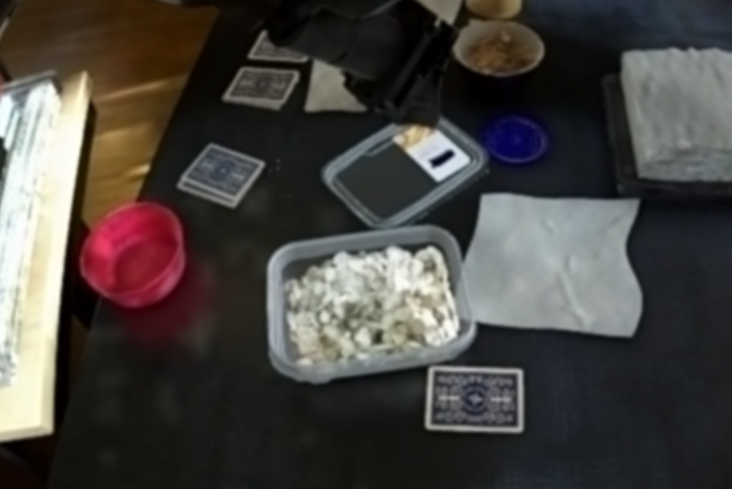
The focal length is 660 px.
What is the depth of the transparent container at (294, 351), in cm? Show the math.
Physical span ≈ 18.1 cm
Edges: (267, 318), (467, 289)
Apparent span = √((467 - 267)² + (318 - 289)²) = 202 px
Distance = focal length × physical span / apparent span = 660 × 18.1 / 202 = 59.1 cm
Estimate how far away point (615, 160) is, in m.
0.730
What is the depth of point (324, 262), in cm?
63.1
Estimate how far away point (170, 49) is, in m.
2.087
